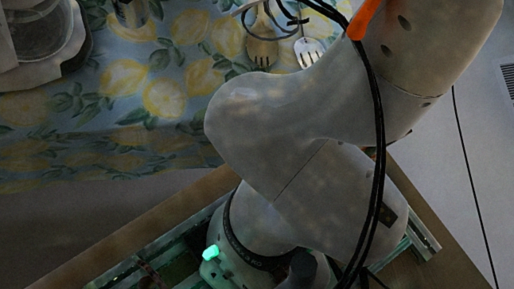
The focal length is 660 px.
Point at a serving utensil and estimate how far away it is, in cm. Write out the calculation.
Position in the image: (271, 49)
Opposite edges: (245, 47), (277, 56)
Size in the image = sqrt((277 - 245)**2 + (56 - 47)**2) = 33 px
Actual size ~ 6.3 cm
Distance from the camera = focal length * actual size / size in the image = 660 * 6.3 / 33 = 126.0 cm
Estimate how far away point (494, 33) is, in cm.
243.4
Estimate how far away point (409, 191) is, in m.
1.165
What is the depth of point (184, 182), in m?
1.909
